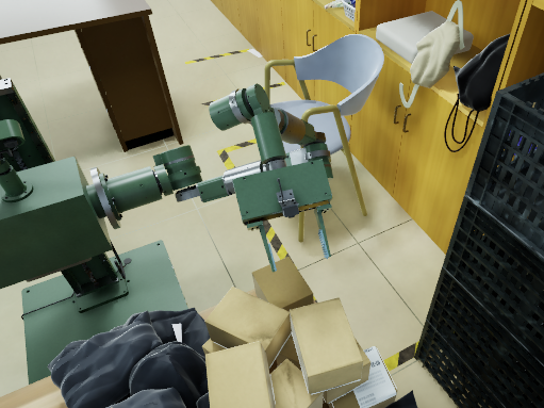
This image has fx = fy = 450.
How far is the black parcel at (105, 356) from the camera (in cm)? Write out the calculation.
True span ≈ 12.6 cm
Edge pixels: (94, 335), (127, 395)
Span in the image = √((127 − 94)² + (395 − 335)²) = 68 px
Depth = focal length × true span / span in the image = 450 × 12.6 / 68 = 83.4 cm
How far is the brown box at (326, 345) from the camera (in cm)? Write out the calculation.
True span ≈ 14.0 cm
Edge pixels: (315, 303), (338, 386)
Span in the image = √((338 − 315)² + (386 − 303)²) = 86 px
Depth = focal length × true span / span in the image = 450 × 14.0 / 86 = 73.3 cm
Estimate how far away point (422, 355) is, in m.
1.66
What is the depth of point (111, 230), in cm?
216.9
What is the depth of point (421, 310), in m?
1.83
